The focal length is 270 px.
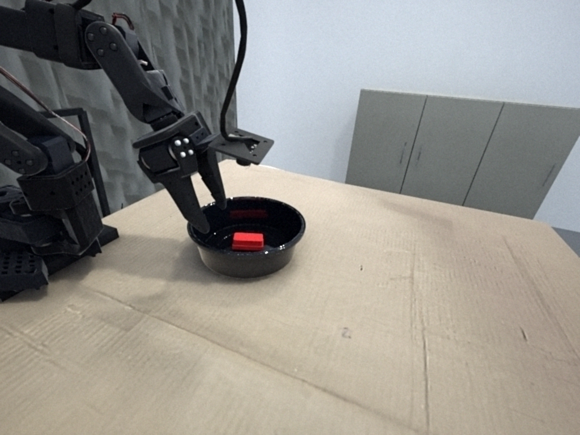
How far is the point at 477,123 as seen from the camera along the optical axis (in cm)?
161.3

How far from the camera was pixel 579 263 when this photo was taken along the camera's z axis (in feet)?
1.24

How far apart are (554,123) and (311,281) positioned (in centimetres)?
192.6

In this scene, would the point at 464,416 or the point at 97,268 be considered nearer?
the point at 464,416

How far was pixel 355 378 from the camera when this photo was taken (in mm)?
218

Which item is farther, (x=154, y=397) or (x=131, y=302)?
(x=131, y=302)

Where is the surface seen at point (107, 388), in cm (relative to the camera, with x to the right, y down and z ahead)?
(-13.2, 12.4, 19.9)

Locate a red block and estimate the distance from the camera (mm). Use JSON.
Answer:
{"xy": [246, 240], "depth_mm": 345}

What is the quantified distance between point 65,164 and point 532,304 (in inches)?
19.47

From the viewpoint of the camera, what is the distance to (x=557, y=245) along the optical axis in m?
0.42

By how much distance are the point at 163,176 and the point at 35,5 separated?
0.13 m

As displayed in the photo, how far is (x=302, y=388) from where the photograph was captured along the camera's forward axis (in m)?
0.21

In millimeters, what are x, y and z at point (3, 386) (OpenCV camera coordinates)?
(-205, 121, 196)

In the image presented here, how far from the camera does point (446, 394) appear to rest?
0.692ft

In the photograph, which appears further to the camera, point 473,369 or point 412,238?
point 412,238

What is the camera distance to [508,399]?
21.0 centimetres

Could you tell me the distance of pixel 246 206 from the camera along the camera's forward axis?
1.317ft

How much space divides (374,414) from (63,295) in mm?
302
